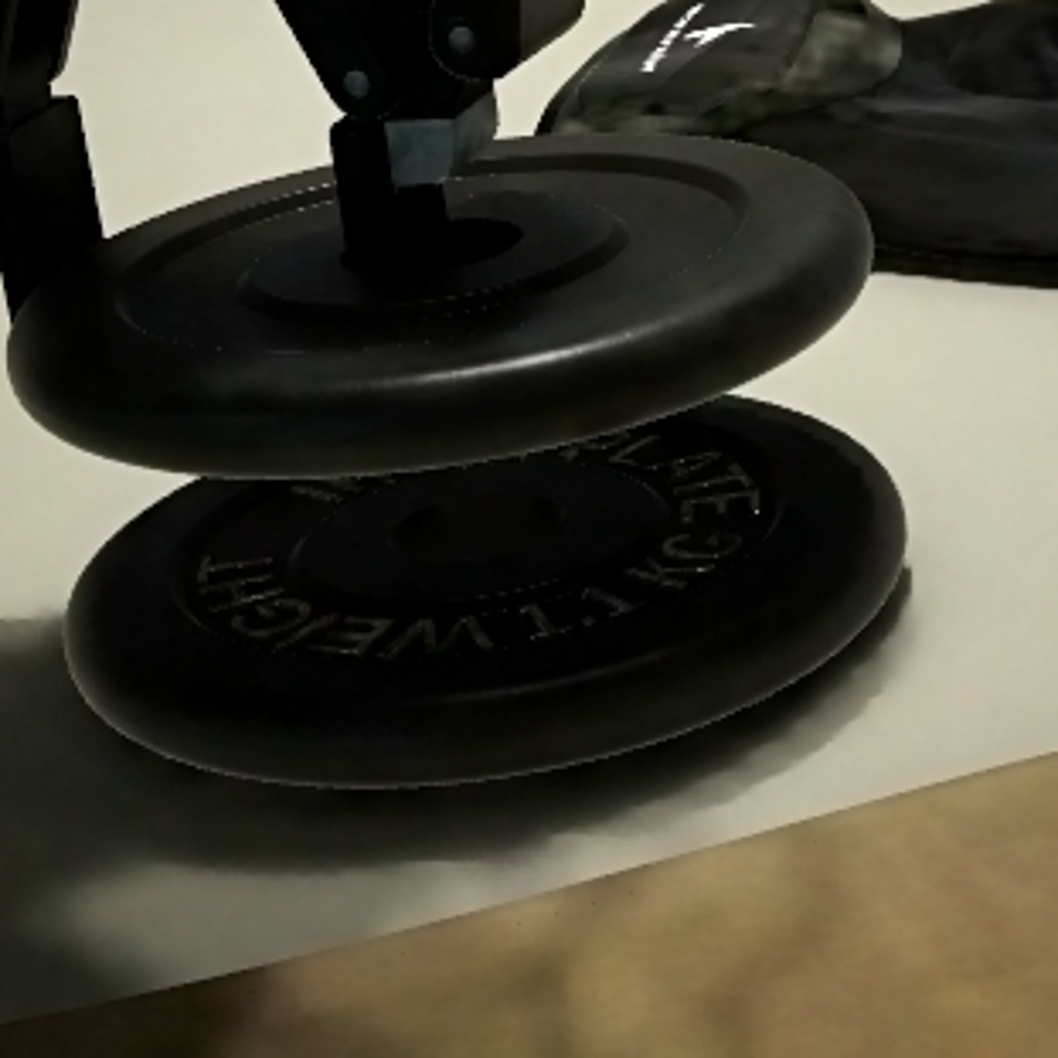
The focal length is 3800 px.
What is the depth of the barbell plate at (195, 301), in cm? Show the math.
Real span ≈ 12.8 cm
Edge pixels: (7, 373), (874, 242)
Apparent span = √((874 − 7)² + (373 − 242)²) = 877 px
Depth = focal length × real span ÷ apparent span = 3800 × 12.8 ÷ 877 = 55.5 cm
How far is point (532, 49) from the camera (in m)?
0.551
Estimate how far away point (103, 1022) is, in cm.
45.6
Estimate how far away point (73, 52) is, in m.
0.962
